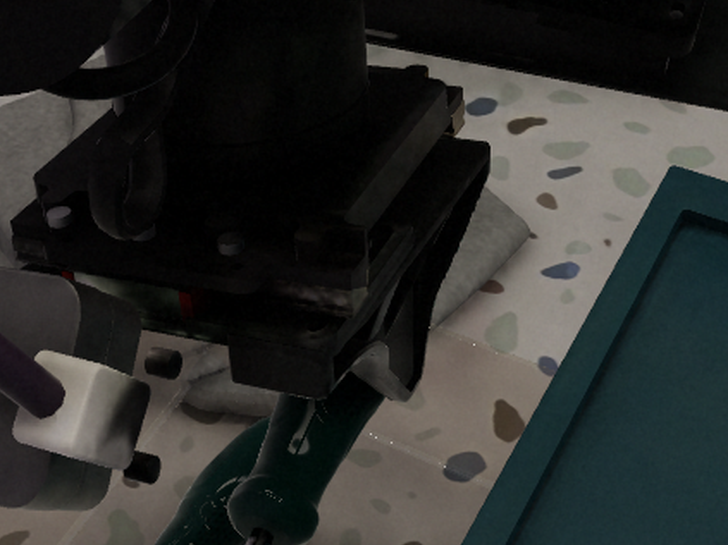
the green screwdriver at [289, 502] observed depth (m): 0.361
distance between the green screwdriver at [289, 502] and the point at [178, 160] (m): 0.105
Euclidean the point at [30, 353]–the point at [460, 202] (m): 0.147
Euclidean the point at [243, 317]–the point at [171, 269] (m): 0.019
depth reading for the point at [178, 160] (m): 0.298
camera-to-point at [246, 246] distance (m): 0.290
